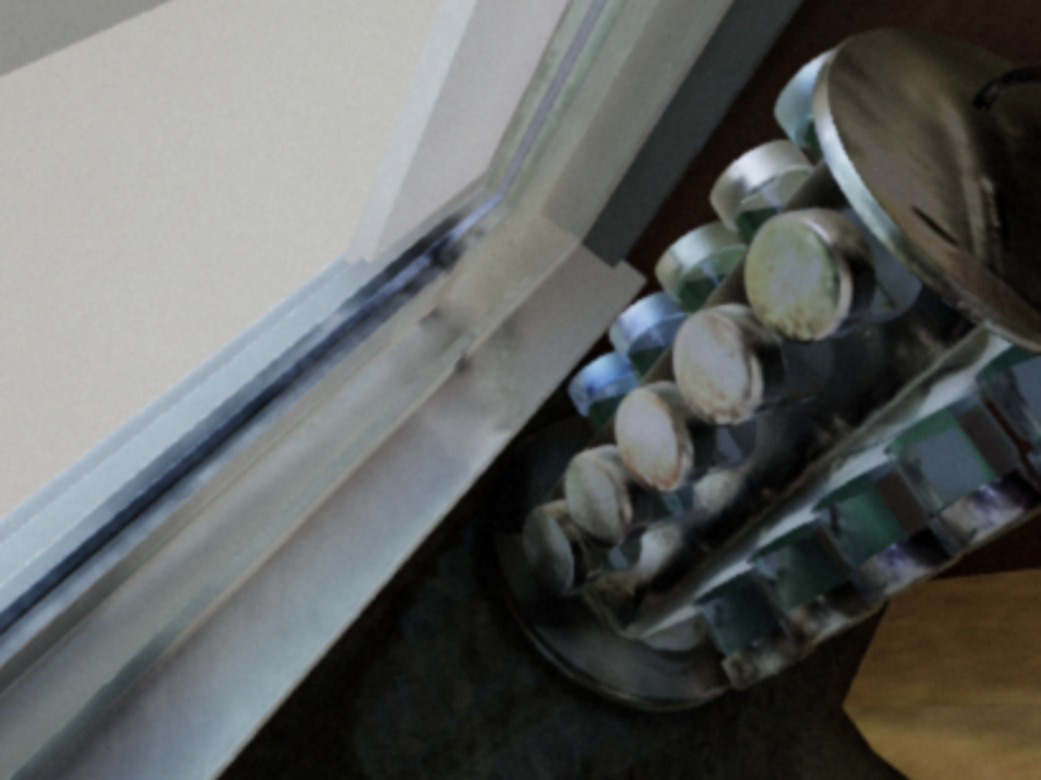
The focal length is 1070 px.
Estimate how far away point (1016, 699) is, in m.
0.531
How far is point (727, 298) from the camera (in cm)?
45.8
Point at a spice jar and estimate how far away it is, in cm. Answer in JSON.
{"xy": [750, 379], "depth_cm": 39.5}
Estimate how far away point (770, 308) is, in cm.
37.9
